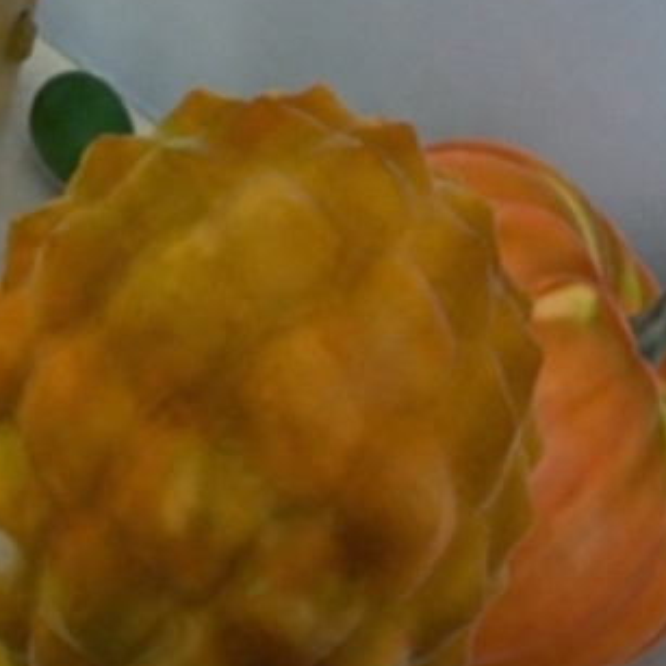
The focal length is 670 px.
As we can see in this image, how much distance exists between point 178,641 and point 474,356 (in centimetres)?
4.6

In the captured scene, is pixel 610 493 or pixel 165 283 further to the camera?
pixel 610 493

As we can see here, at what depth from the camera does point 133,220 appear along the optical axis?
0.246 ft

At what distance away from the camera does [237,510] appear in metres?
0.06

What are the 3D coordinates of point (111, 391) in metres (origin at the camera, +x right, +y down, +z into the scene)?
(-0.023, 0.006, 0.066)

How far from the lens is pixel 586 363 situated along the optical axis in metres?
0.19

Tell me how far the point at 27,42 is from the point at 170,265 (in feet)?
1.07

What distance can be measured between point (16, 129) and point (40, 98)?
0.05 metres

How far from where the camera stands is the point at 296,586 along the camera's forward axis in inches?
2.50

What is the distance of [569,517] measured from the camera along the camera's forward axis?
0.596 ft

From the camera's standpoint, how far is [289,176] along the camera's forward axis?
0.08 meters

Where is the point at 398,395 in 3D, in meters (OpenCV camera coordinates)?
(0.007, 0.006, 0.070)

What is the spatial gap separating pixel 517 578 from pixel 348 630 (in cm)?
13.8

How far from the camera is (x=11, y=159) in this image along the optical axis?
0.36m

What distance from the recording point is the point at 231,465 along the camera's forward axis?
0.06m

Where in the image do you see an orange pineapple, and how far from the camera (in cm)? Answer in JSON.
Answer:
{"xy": [270, 339], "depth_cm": 6.7}
